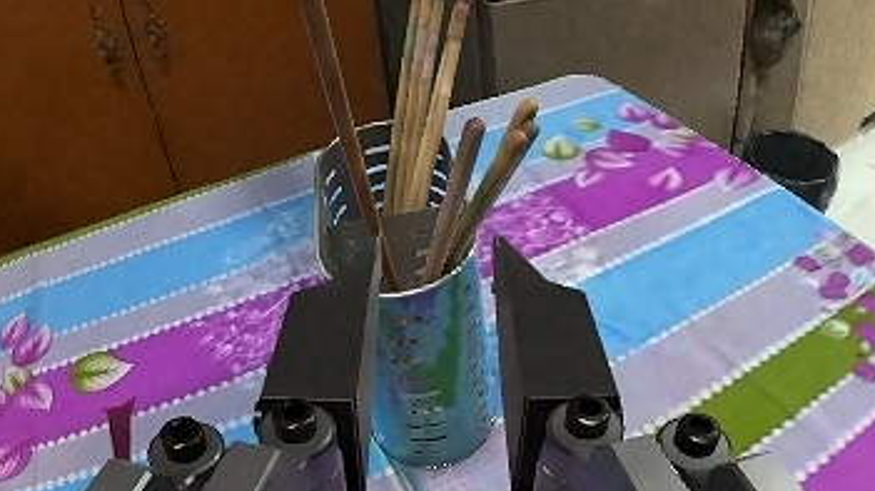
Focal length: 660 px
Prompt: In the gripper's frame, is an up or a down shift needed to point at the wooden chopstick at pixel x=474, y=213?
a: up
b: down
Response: b: down

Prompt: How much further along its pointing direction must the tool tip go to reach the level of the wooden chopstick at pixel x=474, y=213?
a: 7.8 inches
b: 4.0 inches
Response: b: 4.0 inches

